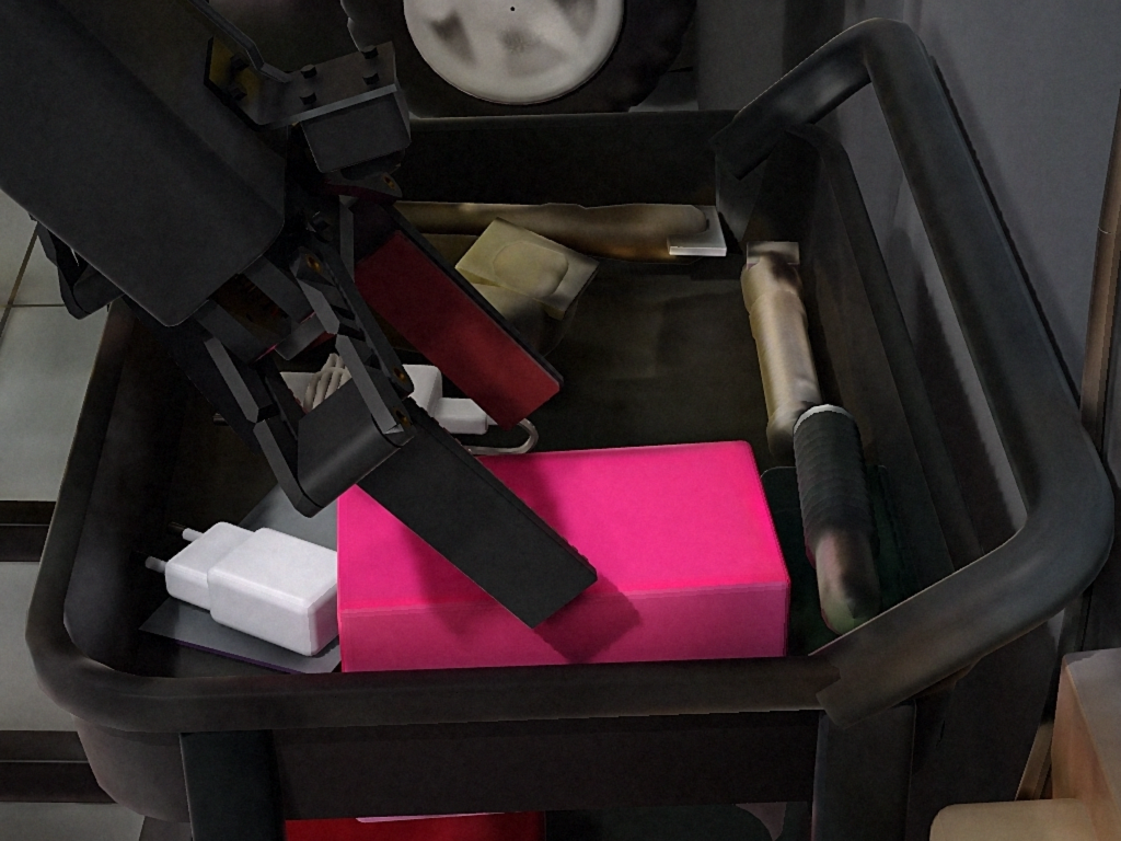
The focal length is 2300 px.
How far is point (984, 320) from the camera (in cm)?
68.3
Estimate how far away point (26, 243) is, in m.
2.286
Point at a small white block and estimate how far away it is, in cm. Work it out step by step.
Pixel: (229, 574)
Opposite edges: (223, 624), (257, 530)
Size in pixels = √((257 − 223)² + (624 − 530)²) = 100 px
Physical size ≈ 3.2 cm
Depth = focal length × physical size / size in pixels = 2300 × 3.2 / 100 = 73.6 cm
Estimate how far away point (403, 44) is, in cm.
104.1
